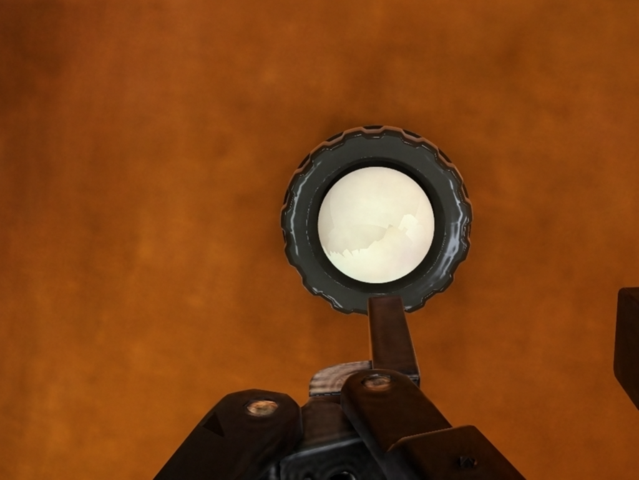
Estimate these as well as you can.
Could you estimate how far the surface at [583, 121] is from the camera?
28.2 centimeters.
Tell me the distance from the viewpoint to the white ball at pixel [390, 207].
21.5 centimeters.
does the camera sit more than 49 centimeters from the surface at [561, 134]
No.
